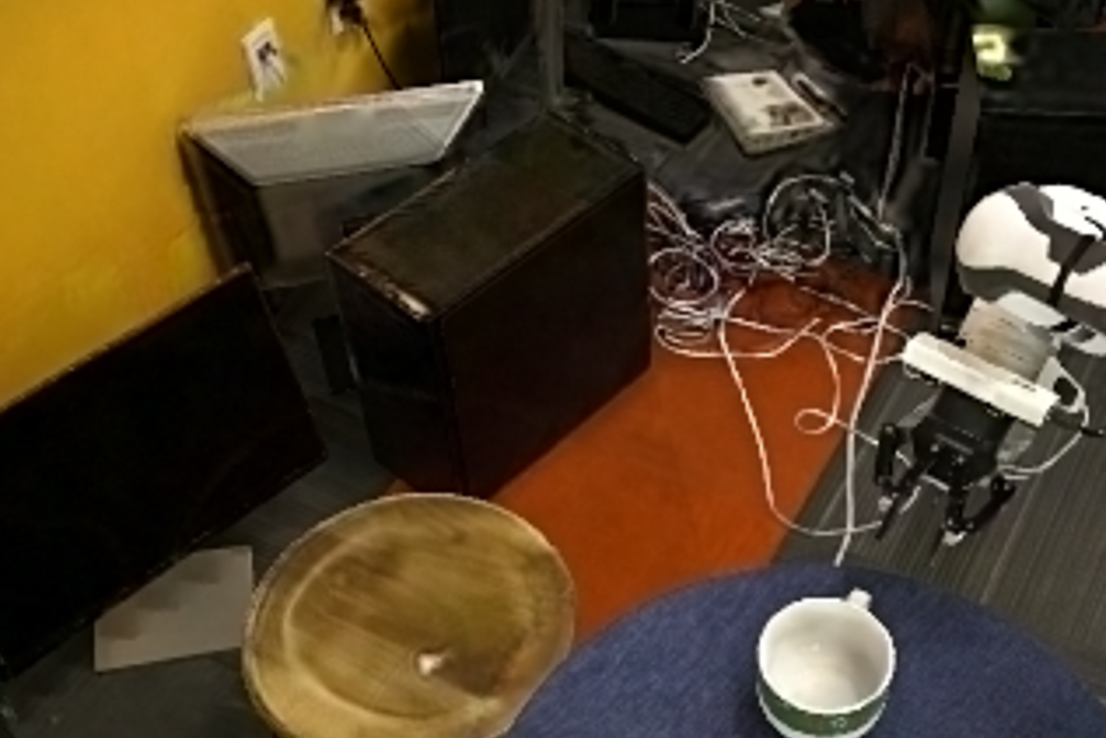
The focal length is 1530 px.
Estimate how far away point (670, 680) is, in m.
1.410
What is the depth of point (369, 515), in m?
1.684
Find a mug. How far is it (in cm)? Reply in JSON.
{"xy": [845, 683], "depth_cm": 140.8}
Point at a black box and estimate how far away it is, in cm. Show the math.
Location: (526, 327)
Opposite edges: (360, 407), (647, 220)
Apparent span = √((647 - 360)² + (407 - 220)²) = 343 px
Actual span ≈ 52.5 cm
Depth = focal length × actual span / apparent span = 1530 × 52.5 / 343 = 234.2 cm
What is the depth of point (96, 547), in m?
2.036
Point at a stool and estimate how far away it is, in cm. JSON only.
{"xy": [379, 687], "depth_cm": 155.6}
